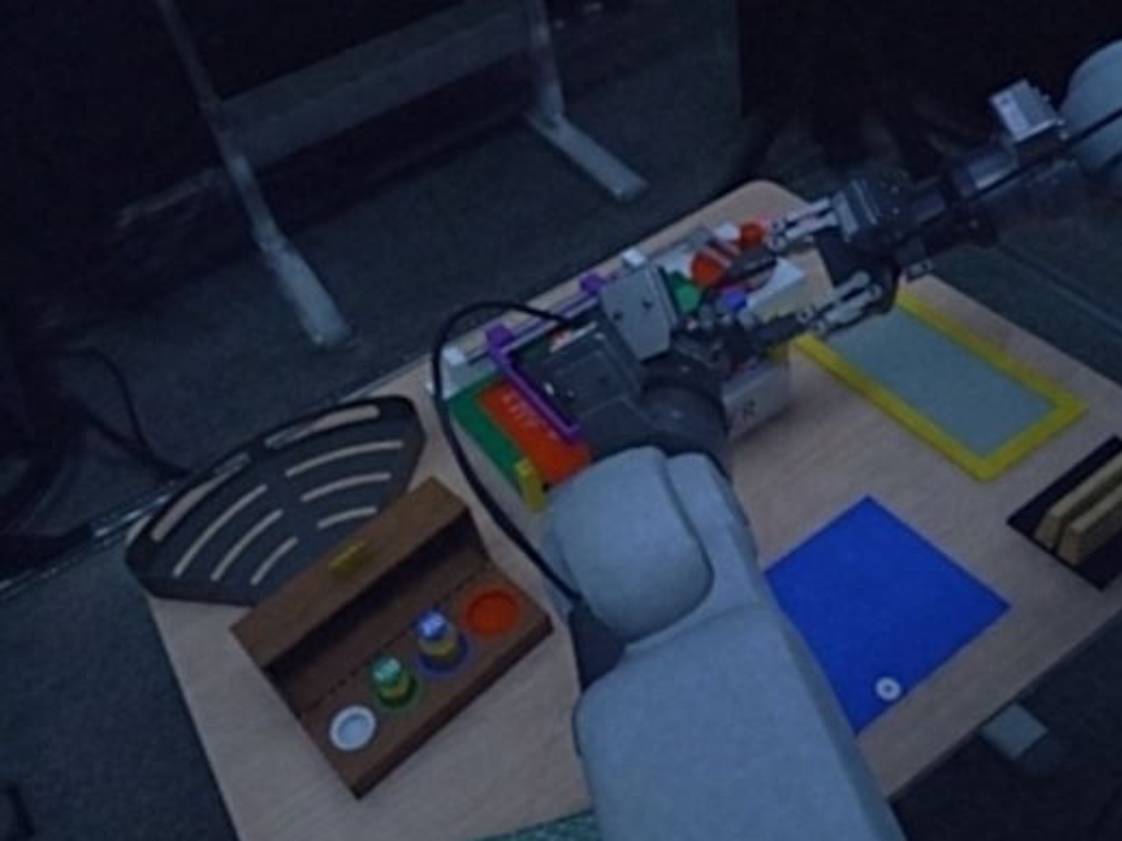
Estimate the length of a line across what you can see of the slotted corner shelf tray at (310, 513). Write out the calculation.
Real size ≈ 29.5 cm
Edges: (149, 596), (411, 400)
Apparent size = sqrt((411 - 149)^2 + (596 - 400)^2) = 327 px
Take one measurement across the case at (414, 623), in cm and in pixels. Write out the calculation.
Real size ≈ 19.4 cm
Edges: (292, 715), (494, 563)
Apparent size = sqrt((494 - 292)^2 + (715 - 563)^2) = 253 px
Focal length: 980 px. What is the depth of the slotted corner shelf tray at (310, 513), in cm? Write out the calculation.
Distance = focal length * real size / apparent size = 980 * 29.5 / 327 = 88.4 cm
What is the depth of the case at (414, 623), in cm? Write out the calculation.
Distance = focal length * real size / apparent size = 980 * 19.4 / 253 = 75.1 cm
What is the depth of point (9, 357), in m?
2.050
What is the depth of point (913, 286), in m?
0.983
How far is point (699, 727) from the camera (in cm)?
35.7
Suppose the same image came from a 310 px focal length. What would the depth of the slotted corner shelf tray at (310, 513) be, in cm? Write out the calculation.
Distance = focal length * real size / apparent size = 310 * 29.5 / 327 = 28.0 cm
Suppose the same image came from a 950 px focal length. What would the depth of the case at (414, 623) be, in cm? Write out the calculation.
Distance = focal length * real size / apparent size = 950 * 19.4 / 253 = 72.8 cm
